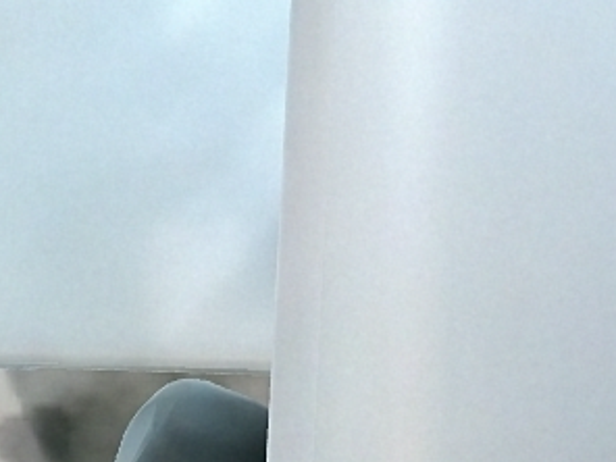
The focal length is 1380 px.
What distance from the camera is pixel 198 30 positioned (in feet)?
1.44

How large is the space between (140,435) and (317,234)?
0.124 feet

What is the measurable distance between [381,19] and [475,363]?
0.044 ft

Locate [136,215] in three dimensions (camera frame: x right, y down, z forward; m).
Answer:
(-0.054, -0.005, 0.438)

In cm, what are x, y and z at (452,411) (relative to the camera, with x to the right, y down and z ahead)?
(0.5, 0.7, 5.1)

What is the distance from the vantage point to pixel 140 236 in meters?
0.44

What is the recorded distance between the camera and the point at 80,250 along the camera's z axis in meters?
0.44

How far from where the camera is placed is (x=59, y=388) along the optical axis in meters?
0.80

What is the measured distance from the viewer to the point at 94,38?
0.45 m

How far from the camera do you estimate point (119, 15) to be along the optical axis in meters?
0.45

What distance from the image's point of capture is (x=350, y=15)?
0.05 m

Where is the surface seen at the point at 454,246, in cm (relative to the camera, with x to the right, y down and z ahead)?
(0.5, 0.1, 5.1)

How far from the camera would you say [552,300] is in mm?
51

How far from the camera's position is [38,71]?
45.0 cm
